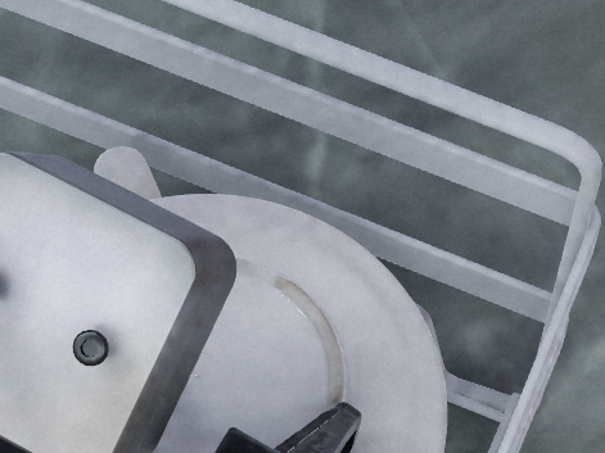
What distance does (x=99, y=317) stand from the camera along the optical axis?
1.390 ft

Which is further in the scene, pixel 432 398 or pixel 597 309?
pixel 597 309

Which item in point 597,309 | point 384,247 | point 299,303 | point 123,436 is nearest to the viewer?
point 123,436

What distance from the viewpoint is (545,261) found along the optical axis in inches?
28.57

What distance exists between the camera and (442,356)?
0.71 meters

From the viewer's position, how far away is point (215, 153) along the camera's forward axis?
2.423 ft

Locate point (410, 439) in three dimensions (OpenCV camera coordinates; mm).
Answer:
(24, 47, 599)

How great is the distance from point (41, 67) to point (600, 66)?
0.16m

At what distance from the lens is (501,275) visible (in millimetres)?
657

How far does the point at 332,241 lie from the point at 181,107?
5.19 inches

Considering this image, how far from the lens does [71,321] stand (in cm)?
42.5

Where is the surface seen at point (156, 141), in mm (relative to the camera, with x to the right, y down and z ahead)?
(-37, -21, 672)

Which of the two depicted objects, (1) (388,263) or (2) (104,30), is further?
(1) (388,263)

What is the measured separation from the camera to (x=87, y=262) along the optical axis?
1.391 ft

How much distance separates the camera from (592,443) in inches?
27.61

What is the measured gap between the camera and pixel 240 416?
1.944 feet

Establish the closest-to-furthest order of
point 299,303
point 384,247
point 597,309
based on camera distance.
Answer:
point 299,303 → point 384,247 → point 597,309

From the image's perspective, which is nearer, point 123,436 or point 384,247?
point 123,436

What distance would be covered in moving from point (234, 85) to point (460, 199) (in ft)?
0.41

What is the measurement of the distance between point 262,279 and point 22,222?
186 millimetres

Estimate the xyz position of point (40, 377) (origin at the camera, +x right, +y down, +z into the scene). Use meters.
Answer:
(-0.041, 0.024, 0.426)

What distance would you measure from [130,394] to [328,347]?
179 mm

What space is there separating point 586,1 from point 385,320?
0.608ft
